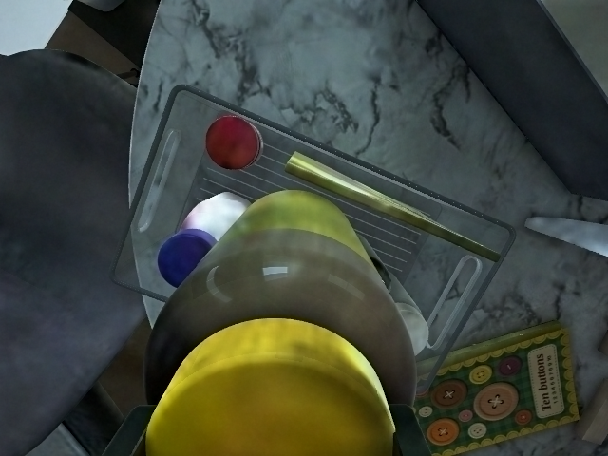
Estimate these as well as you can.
At what distance from the camera does the white sheet @ (589,234) appear?
=> 0.320 m
Calculate the distance from the thin yellow-green slab @ (423,223) to the white sheet @ (589,234).
=> 0.213 m
At what distance from the camera does the thin yellow-green slab @ (423,223) appear?
=> 0.213 m
How far back is the spot at pixel (68,225) relative to the spot at pixel (227,366), as seen by the camera?
=> 0.610 m
